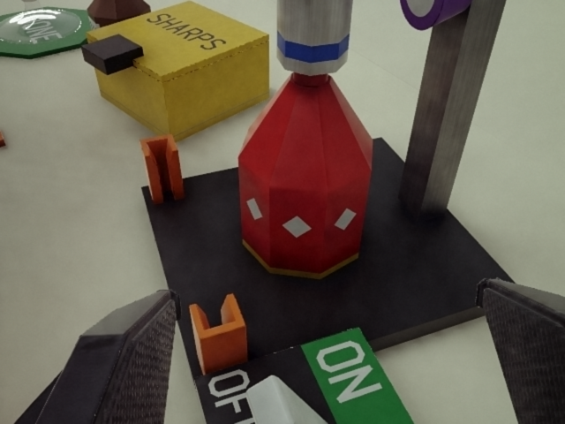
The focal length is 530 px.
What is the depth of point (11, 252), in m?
0.26
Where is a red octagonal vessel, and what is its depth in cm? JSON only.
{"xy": [299, 131], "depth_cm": 19.6}
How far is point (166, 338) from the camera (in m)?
0.09
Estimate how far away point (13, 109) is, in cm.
35.7
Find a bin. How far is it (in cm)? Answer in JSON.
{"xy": [150, 76], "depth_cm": 30.5}
